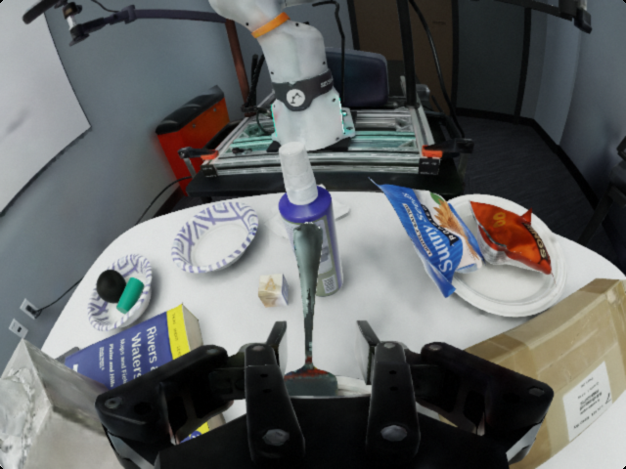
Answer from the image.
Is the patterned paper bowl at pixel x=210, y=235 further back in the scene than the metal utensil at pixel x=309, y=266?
yep
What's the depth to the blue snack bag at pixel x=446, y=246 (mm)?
248
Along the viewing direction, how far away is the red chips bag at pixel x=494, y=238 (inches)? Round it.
11
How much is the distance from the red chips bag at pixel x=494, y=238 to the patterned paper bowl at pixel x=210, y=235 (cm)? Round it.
44
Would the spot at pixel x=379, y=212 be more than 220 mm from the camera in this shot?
yep
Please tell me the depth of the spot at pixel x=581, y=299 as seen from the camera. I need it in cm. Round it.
18
